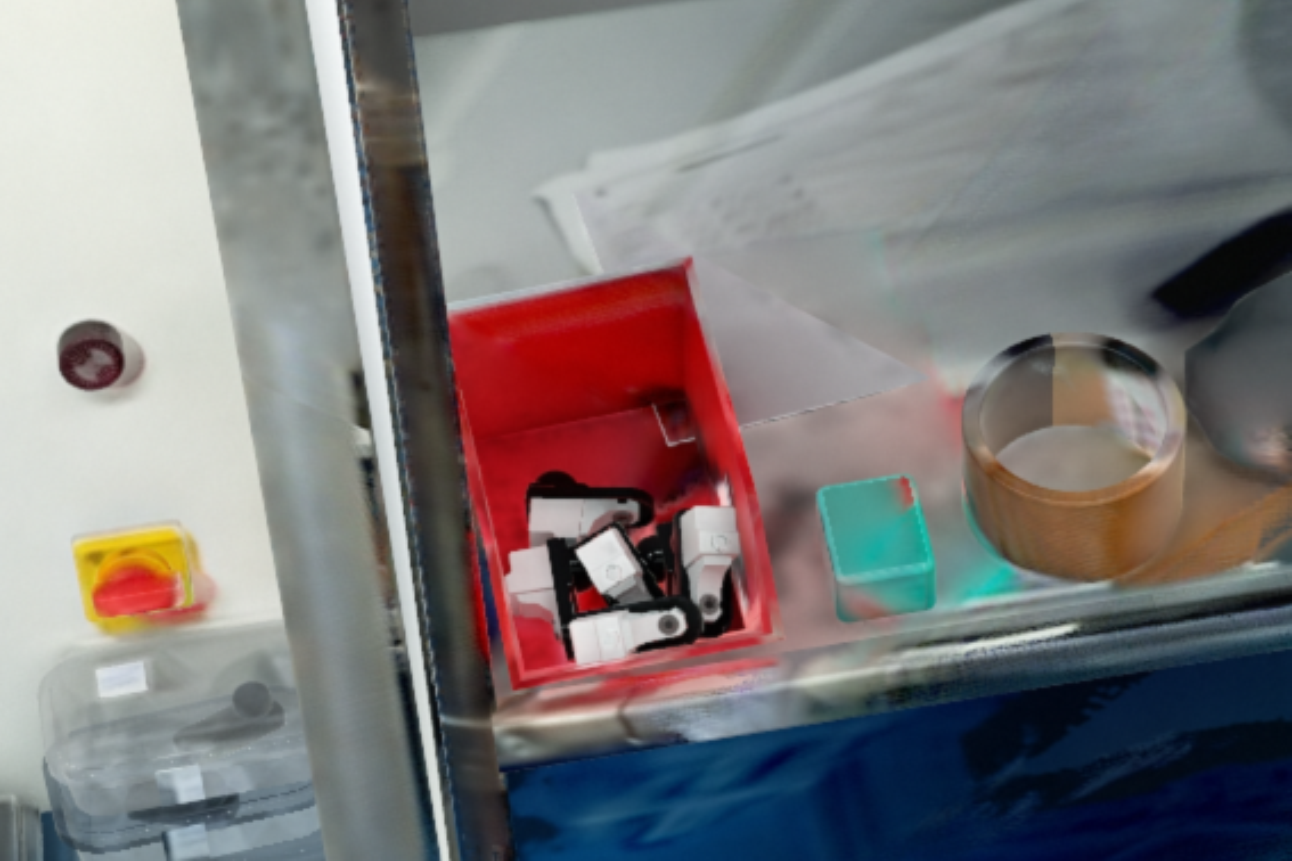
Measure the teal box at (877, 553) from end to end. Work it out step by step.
Physical size ≈ 5.7 cm
Opposite edges: (865, 480), (888, 616)
Size in pixels = √((888 − 865)² + (616 − 480)²) = 138 px
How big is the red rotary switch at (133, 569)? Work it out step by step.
Physical size ≈ 5.2 cm
Opposite edges: (77, 579), (189, 560)
Size in pixels = √((189 − 77)² + (579 − 560)²) = 114 px
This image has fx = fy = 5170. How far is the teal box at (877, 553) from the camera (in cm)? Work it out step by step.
Depth = focal length × physical size / size in pixels = 5170 × 5.7 / 138 = 213.5 cm
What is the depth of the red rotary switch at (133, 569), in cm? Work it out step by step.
Depth = focal length × physical size / size in pixels = 5170 × 5.2 / 114 = 235.8 cm
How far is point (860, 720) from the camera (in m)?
2.478
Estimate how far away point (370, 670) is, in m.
1.885
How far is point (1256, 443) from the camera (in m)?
2.140
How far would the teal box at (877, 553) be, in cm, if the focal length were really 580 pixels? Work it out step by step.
Depth = focal length × physical size / size in pixels = 580 × 5.7 / 138 = 24.0 cm
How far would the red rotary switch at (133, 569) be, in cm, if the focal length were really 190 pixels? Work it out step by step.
Depth = focal length × physical size / size in pixels = 190 × 5.2 / 114 = 8.7 cm
